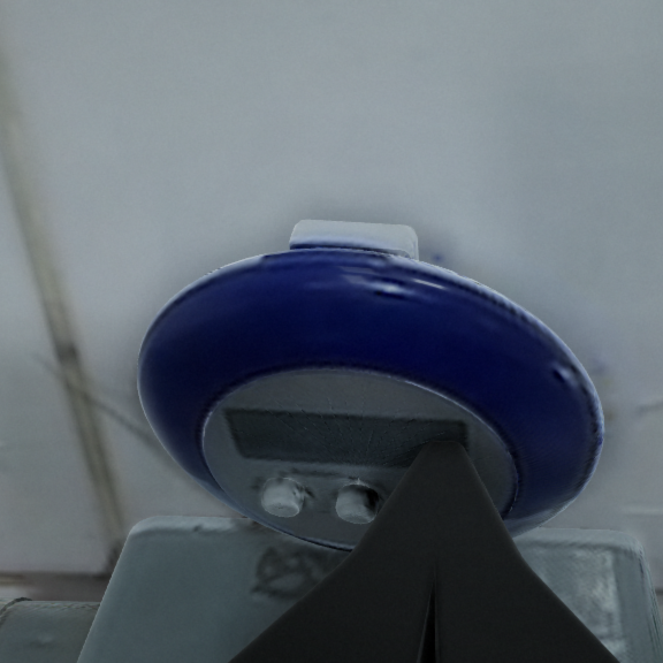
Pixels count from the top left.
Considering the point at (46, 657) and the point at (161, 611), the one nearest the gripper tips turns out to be the point at (161, 611).
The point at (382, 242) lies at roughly 103 millimeters from the camera.
